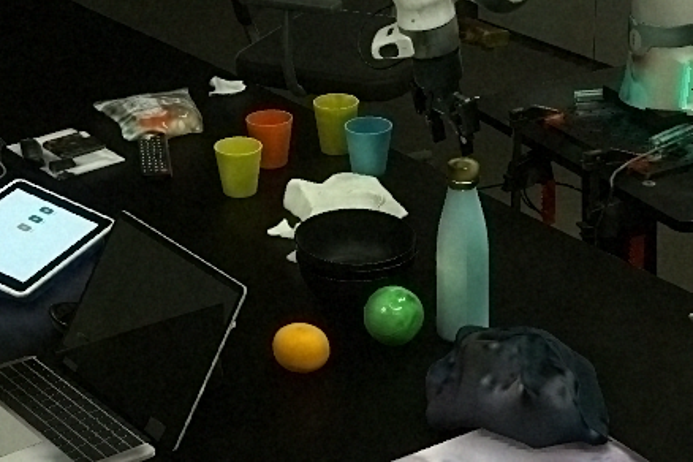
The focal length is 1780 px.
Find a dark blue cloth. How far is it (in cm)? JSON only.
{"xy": [502, 366], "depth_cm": 217.6}
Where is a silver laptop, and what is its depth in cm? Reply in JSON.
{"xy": [135, 301], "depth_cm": 236.5}
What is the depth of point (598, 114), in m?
2.96
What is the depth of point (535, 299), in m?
2.54
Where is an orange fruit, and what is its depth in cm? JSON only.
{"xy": [314, 353], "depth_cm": 234.8}
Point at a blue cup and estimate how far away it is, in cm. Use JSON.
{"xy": [361, 140], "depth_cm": 293.8}
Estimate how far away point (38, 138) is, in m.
3.22
